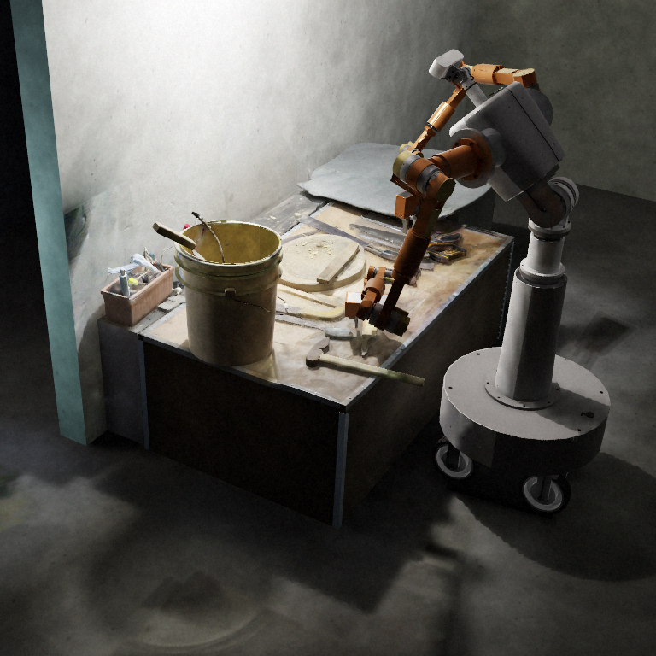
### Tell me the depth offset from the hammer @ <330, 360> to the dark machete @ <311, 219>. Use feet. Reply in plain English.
Approximately 3.1 feet.

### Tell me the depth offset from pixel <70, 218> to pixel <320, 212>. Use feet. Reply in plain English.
Approximately 3.5 feet.

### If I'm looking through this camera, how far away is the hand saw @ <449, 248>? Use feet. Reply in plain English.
Around 12.8 feet.

